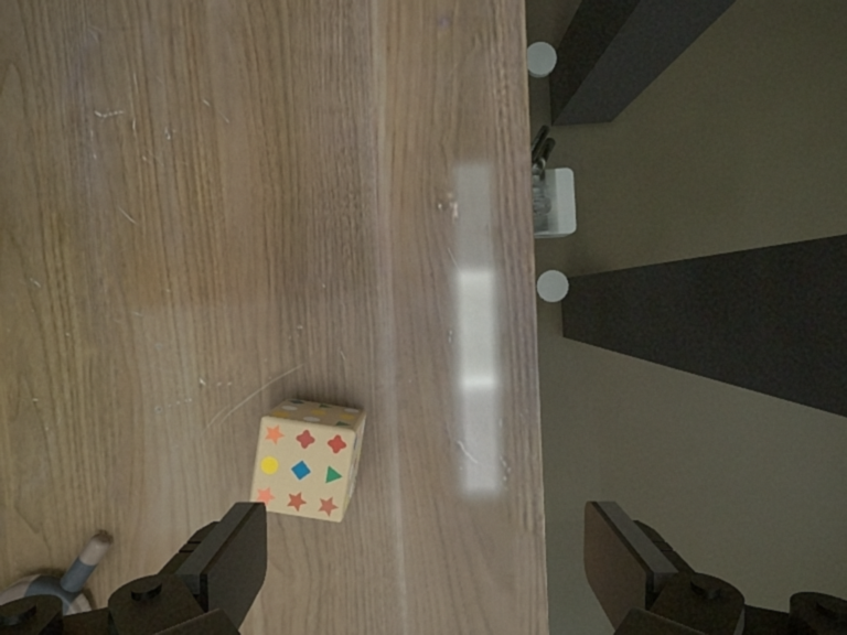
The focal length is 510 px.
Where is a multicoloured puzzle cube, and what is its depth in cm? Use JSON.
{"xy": [323, 456], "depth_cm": 30.6}
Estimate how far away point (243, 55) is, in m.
0.355
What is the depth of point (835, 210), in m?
1.210
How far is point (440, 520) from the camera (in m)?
0.365
